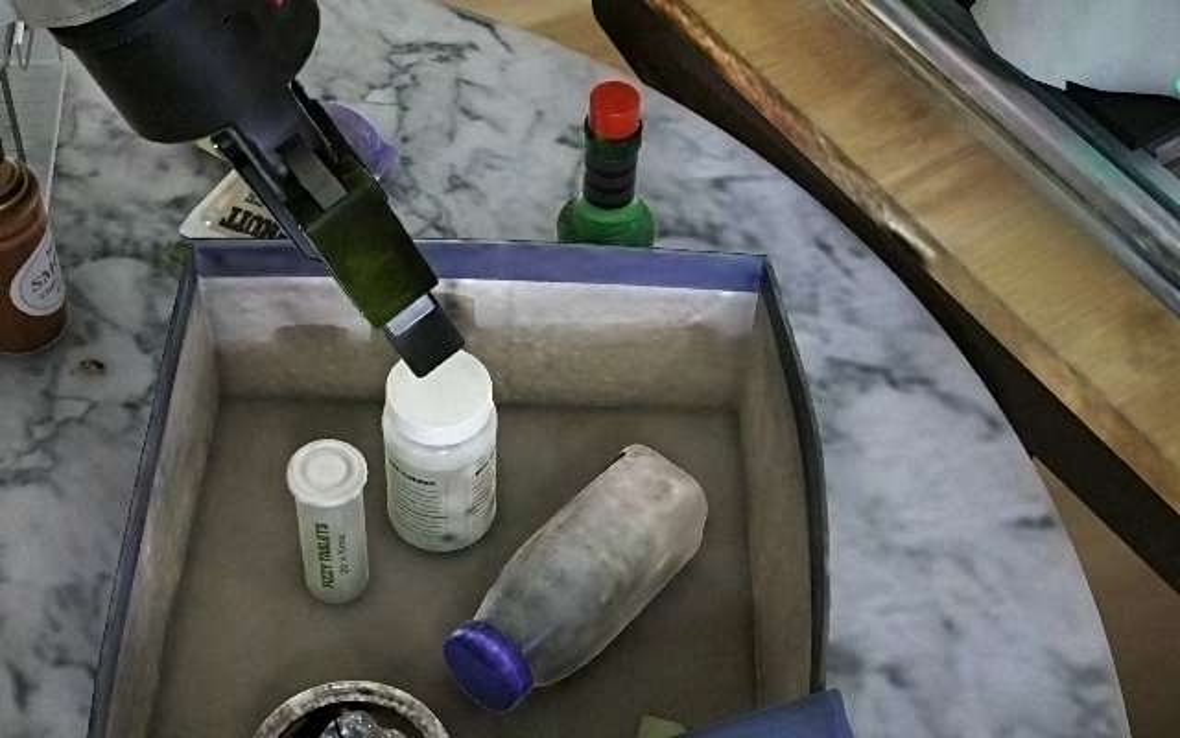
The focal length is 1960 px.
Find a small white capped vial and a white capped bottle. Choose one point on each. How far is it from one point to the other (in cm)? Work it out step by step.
Small white capped vial: pixel (327, 578), depth ≈ 89.4 cm
White capped bottle: pixel (448, 499), depth ≈ 89.7 cm
Difference across the image ≈ 6.6 cm
Depth difference = 89.7 − 89.4 = 0.3 cm
Total distance = √(difference across the image² + depth difference²) = √(6.6² + 0.3²) = 6.6 cm
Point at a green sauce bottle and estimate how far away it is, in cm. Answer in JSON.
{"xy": [609, 181], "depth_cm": 90.2}
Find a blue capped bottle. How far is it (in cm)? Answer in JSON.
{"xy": [638, 532], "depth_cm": 86.3}
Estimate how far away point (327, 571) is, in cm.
88.9
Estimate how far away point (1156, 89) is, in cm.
100.7
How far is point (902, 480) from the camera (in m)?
0.974
